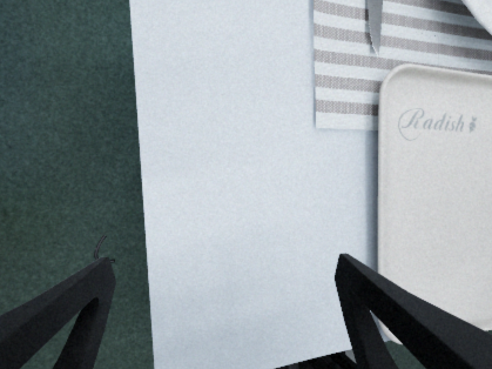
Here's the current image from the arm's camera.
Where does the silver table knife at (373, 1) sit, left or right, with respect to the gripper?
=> Right
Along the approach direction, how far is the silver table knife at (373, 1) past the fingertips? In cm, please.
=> ~23.8 cm
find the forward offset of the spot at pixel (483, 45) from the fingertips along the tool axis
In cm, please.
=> ~26.7 cm
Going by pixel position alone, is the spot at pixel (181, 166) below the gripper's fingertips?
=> No
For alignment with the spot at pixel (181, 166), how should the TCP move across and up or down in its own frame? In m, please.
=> Left 0.037 m; down 0.014 m
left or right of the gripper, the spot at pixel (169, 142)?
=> Left
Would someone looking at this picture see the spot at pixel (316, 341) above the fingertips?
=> No
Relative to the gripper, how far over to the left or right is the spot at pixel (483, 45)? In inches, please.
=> Right 11.0 in
